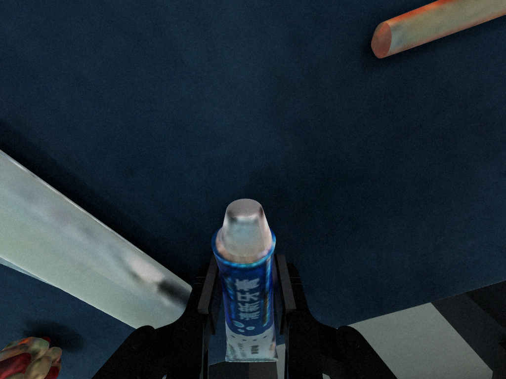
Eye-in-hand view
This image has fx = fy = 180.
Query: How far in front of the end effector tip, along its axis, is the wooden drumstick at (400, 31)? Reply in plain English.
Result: Something like 2.0 cm.
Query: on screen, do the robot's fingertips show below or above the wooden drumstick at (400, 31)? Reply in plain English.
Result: In the 2D image, the robot's fingertips are below the wooden drumstick at (400, 31).
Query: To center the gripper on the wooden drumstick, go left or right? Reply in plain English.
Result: For the wooden drumstick, it's right.
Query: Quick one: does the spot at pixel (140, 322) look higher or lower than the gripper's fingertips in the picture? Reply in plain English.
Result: In the picture, the spot at pixel (140, 322) appears lower than the gripper's fingertips.
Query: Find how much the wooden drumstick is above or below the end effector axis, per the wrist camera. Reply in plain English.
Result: 12.8 cm up in the wrist view.
